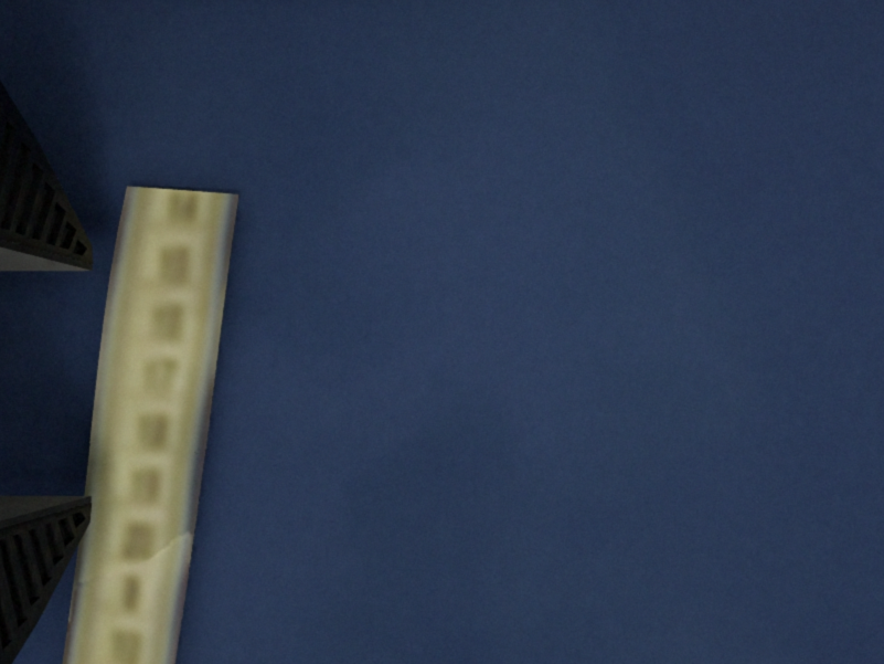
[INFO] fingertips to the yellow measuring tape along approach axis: 1.4 centimetres
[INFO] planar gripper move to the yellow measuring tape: 2.0 centimetres to the right / 0.5 centimetres down
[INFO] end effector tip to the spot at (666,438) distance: 11.3 centimetres
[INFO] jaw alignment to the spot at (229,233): 3.2 centimetres to the right / 2.7 centimetres up
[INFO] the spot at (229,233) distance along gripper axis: 1.4 centimetres
